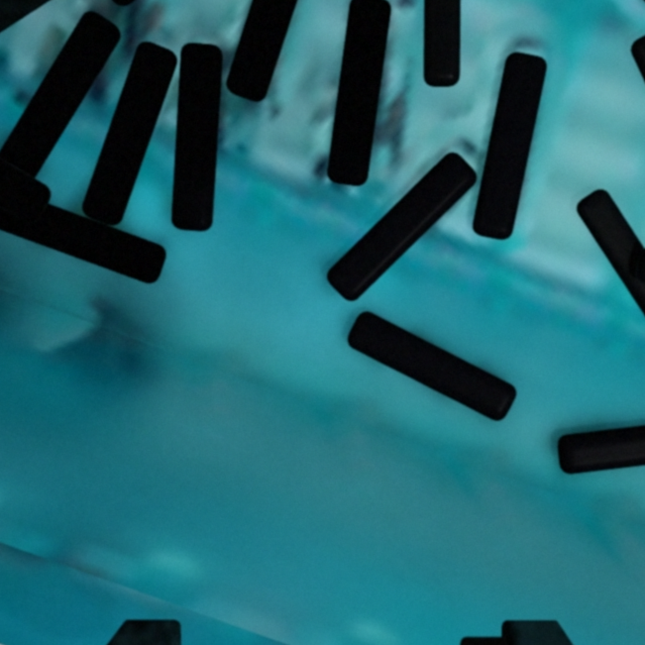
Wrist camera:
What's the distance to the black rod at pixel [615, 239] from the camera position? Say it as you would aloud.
One hundred fifty-three millimetres
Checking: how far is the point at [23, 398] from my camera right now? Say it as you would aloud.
One hundred twenty-six millimetres
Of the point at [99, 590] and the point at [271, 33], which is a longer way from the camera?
The point at [271, 33]
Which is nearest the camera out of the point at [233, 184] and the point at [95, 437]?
The point at [95, 437]
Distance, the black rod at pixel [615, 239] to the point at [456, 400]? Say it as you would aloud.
Thirty-three millimetres
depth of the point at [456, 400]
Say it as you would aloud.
One hundred fifty-six millimetres
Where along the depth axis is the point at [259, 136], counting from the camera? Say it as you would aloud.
One hundred fifty-seven millimetres
